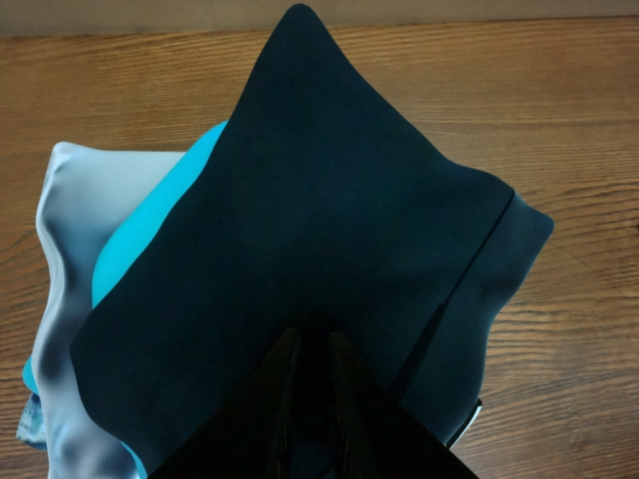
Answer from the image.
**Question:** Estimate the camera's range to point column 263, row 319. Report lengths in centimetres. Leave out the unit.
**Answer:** 10.6

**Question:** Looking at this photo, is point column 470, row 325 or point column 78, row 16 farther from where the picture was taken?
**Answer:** point column 78, row 16

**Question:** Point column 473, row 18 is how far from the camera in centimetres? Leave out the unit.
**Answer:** 36.0

